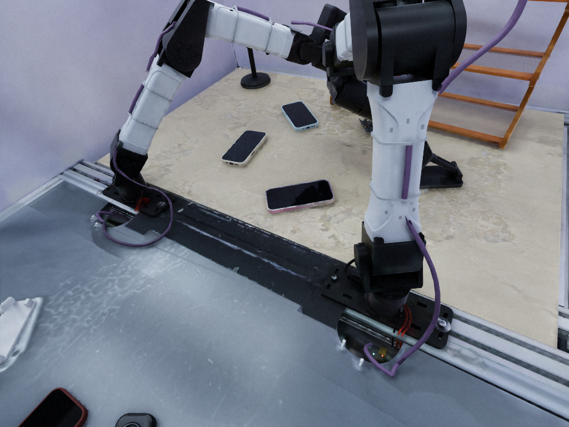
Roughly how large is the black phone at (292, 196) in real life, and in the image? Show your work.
True span ≈ 15.0 cm
Edge pixels: (266, 201), (332, 190)
Apparent span = sqrt((332 - 266)^2 + (201 - 190)^2) = 67 px
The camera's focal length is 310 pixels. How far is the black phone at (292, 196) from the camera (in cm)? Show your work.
Depth = focal length * true span / apparent span = 310 * 15.0 / 67 = 69.4 cm
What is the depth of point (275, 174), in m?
0.778
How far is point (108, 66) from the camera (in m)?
0.895
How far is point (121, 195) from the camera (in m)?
0.724
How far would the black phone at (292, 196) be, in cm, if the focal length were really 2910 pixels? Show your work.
Depth = focal length * true span / apparent span = 2910 * 15.0 / 67 = 651.5 cm
